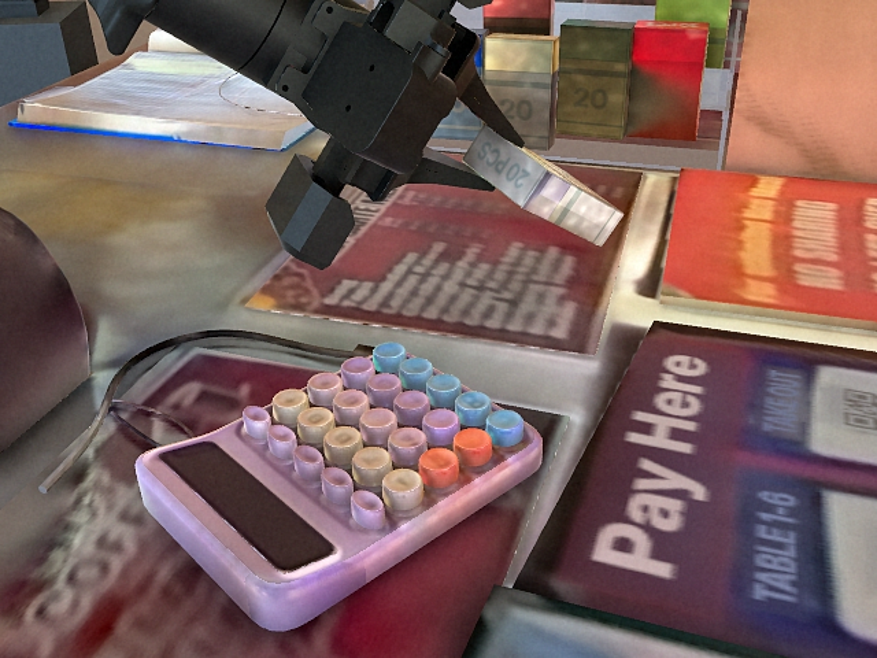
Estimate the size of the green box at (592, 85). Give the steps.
Actual size ≈ 8.7 cm
Opposite edges: (588, 136), (598, 20)
Apparent size = sqrt((598 - 588)^2 + (136 - 20)^2) = 116 px
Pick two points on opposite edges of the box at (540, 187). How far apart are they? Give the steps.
Actual size ≈ 10.0 cm
Opposite edges: (470, 146), (613, 230)
Apparent size = sqrt((613 - 470)^2 + (230 - 146)^2) = 166 px
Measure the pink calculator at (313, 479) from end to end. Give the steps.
Actual size ≈ 14.0 cm
Opposite edges: (193, 558), (460, 383)
Apparent size = sqrt((460 - 193)^2 + (558 - 383)^2) = 319 px
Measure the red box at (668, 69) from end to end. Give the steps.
Actual size ≈ 8.9 cm
Opposite edges: (663, 139), (672, 20)
Apparent size = sqrt((672 - 663)^2 + (139 - 20)^2) = 119 px
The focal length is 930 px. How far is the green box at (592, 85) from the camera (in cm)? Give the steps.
Depth = focal length * actual size / apparent size = 930 * 8.7 / 116 = 69.7 cm
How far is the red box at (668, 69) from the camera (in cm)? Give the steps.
Depth = focal length * actual size / apparent size = 930 * 8.9 / 119 = 69.6 cm
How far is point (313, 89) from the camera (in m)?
0.425
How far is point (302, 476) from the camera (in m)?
0.388
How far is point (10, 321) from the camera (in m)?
0.413
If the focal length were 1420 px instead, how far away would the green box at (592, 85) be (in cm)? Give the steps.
Depth = focal length * actual size / apparent size = 1420 * 8.7 / 116 = 106.5 cm
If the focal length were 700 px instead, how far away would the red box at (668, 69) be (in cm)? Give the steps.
Depth = focal length * actual size / apparent size = 700 * 8.9 / 119 = 52.4 cm
